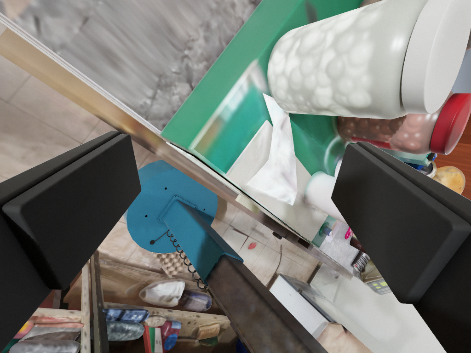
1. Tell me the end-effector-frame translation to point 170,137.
Left 0.089 meters, down 0.053 meters, forward 0.195 meters
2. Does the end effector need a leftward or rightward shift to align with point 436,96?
Right
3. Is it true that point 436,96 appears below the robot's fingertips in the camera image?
No
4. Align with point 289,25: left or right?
Right
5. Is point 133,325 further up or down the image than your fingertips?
Down
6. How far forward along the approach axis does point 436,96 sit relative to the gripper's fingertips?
0.110 meters
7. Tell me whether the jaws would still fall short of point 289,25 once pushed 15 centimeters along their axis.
Yes
